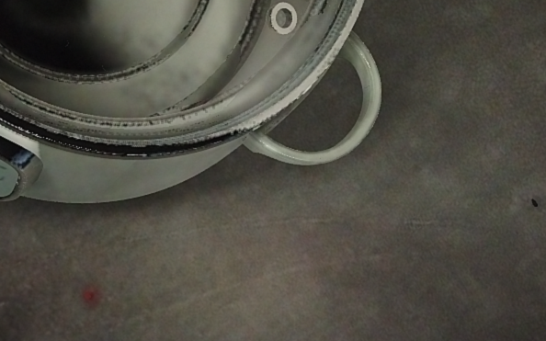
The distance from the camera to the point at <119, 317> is 82.5 cm.
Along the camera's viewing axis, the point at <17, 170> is 70.9 cm out.
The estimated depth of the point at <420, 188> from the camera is 89.0 cm.
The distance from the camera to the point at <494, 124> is 91.1 cm.
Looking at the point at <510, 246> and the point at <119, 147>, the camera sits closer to the point at <119, 147>.
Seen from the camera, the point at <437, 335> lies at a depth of 88.0 cm.
